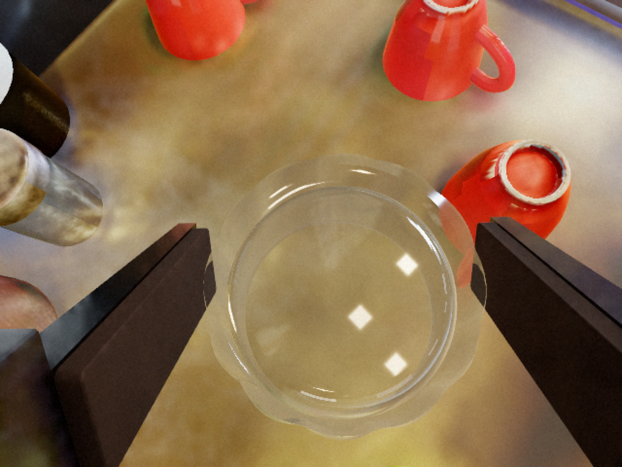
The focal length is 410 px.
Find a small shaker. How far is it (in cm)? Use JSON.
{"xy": [80, 217], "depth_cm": 23.4}
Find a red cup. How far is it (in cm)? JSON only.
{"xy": [428, 37], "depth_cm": 22.6}
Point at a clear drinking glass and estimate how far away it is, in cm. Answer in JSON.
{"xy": [370, 316], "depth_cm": 7.6}
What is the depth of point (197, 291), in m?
0.077
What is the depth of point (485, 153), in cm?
20.9
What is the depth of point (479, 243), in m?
0.080
